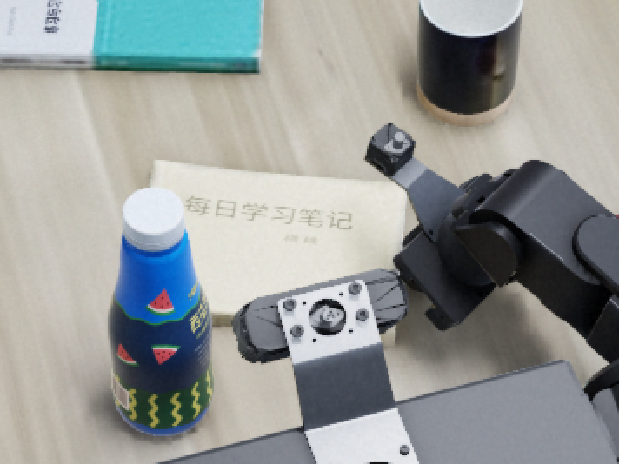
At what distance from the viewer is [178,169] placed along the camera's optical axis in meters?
2.411

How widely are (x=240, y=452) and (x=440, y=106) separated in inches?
29.77

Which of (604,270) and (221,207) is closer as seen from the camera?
(604,270)

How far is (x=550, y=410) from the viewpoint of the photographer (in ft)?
5.770

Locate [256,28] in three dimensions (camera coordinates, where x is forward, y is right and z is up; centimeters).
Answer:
(249.8, -4.1, 15.8)

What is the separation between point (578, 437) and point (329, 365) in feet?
0.463

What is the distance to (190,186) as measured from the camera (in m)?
2.403

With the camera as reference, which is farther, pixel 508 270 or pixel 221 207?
pixel 221 207

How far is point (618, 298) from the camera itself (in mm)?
2151

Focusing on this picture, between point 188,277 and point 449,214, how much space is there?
0.696ft

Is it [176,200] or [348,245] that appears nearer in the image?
[176,200]

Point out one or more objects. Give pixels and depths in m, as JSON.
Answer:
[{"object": "teal book", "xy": [120, 6], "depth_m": 2.517}, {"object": "black mug", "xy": [454, 70], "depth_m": 2.413}, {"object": "blue drink bottle", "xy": [157, 338], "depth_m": 2.188}]

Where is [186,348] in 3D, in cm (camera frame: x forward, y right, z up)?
(220.2, -8.4, -8.0)

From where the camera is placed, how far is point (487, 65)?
2.409 m

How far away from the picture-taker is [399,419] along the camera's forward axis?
1.751 m

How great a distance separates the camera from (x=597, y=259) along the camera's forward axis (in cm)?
215.2

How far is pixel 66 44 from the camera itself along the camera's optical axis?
8.175 feet

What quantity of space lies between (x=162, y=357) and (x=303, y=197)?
0.247m
